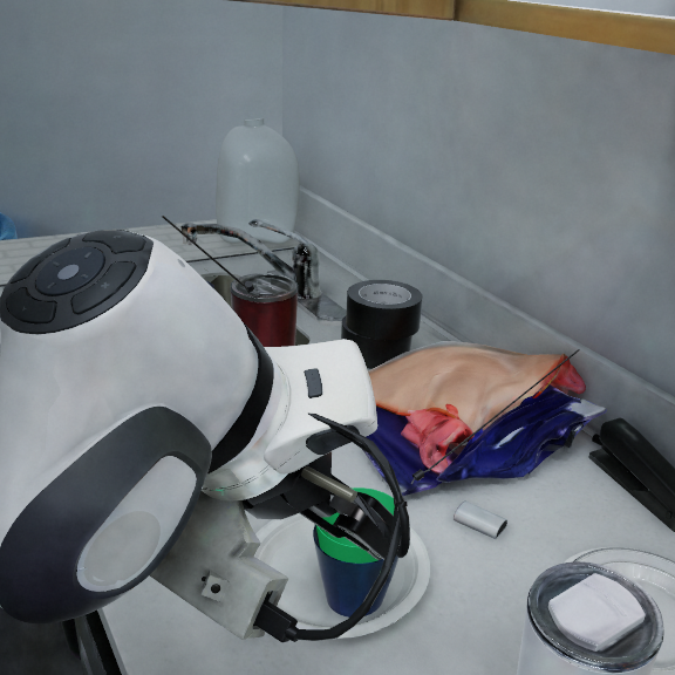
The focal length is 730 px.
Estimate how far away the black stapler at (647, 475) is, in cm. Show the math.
Real size ≈ 5.8 cm
Endpoints: (631, 494), (664, 457)
Apparent size = √((664 − 631)² + (494 − 457)²) = 50 px
Depth = focal length × real size / apparent size = 730 × 5.8 / 50 = 84.7 cm
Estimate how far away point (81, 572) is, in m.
0.317
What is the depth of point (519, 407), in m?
0.911
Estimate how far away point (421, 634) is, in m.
0.645
